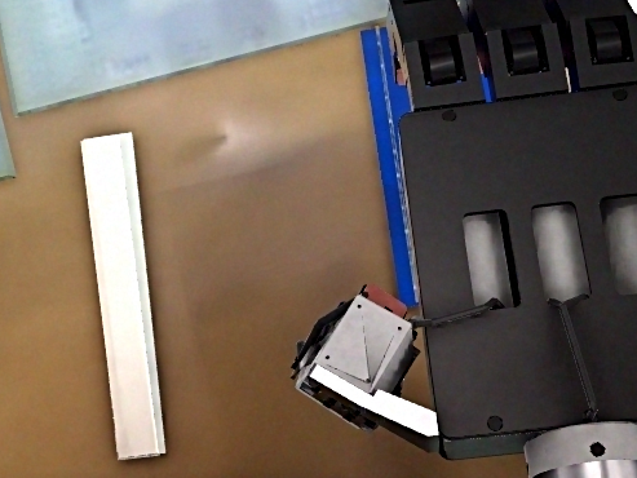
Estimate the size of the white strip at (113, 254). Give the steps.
Actual size ≈ 17.9 cm
Edge pixels: (100, 138), (138, 455)
Size in pixels = √((138 - 100)² + (455 - 138)²) = 319 px
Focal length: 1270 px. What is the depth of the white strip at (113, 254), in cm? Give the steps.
Distance = focal length × actual size / size in pixels = 1270 × 17.9 / 319 = 71.3 cm
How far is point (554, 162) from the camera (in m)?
0.483
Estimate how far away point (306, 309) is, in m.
0.700
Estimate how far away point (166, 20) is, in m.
0.724
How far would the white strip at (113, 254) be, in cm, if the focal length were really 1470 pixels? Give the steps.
Distance = focal length × actual size / size in pixels = 1470 × 17.9 / 319 = 82.5 cm
